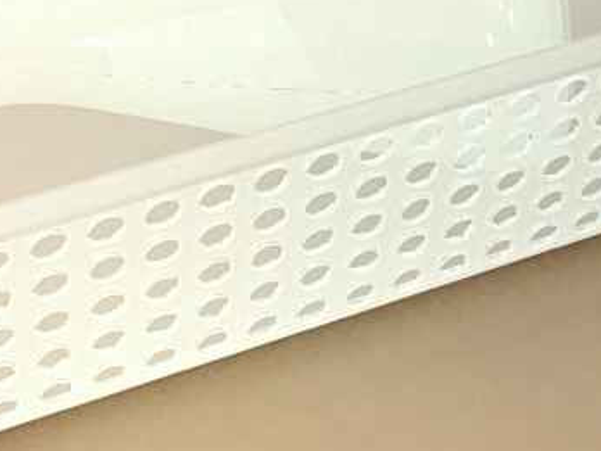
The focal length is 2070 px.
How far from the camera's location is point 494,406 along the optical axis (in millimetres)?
465

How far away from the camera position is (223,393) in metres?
0.47

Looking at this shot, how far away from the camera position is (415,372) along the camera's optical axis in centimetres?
47.1

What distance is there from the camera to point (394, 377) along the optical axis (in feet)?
1.54

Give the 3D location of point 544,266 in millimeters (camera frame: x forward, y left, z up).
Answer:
(495, -59, -10)

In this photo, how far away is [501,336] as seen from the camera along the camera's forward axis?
1.572ft

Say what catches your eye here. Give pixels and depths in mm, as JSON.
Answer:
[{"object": "white plastic basket", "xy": [85, 241], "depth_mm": 418}]

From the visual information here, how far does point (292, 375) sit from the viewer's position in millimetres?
470

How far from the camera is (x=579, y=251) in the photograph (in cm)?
49.9

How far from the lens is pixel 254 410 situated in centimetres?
46.2
